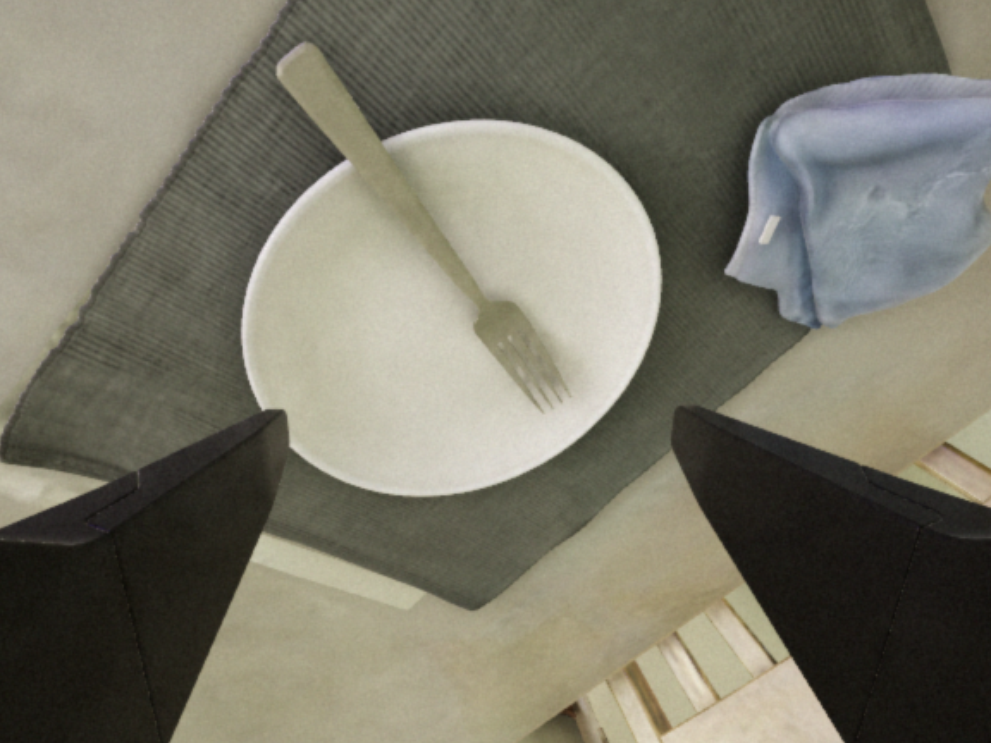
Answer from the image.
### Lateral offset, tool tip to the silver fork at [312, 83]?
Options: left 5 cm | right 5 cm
left 5 cm

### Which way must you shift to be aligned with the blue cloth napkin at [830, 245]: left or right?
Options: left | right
right

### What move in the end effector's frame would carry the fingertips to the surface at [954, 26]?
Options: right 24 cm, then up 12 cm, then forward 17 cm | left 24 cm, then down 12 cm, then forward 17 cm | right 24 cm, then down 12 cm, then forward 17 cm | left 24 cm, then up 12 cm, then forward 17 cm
right 24 cm, then up 12 cm, then forward 17 cm

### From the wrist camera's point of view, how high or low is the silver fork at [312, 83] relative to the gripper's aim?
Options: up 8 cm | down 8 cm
up 8 cm

